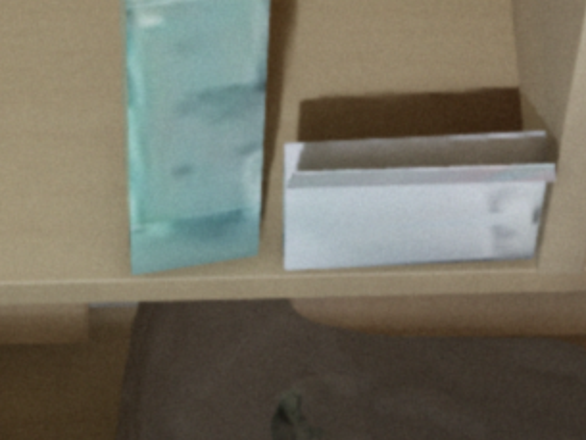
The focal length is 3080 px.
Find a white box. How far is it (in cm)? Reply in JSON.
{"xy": [333, 189], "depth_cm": 118.3}
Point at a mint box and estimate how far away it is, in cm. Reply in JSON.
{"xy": [185, 95], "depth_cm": 113.5}
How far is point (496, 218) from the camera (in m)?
1.209
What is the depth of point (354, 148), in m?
1.180
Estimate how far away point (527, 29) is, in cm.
125.1
